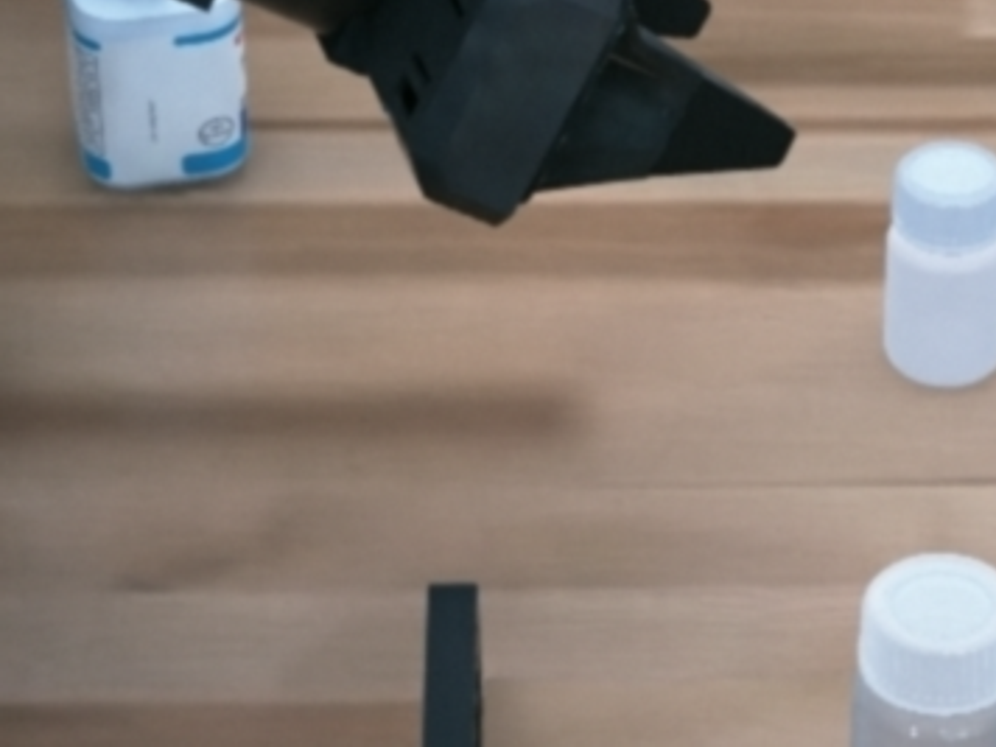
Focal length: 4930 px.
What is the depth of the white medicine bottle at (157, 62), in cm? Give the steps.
True size: about 5.0 cm
Opposite edges: (70, 70), (242, 56)
Size in the image = sqrt((242 - 70)^2 + (70 - 56)^2) = 173 px
Depth = focal length * true size / size in the image = 4930 * 5.0 / 173 = 142.5 cm
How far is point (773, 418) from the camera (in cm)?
134.3
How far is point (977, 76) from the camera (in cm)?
148.1
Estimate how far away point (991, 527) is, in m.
1.305
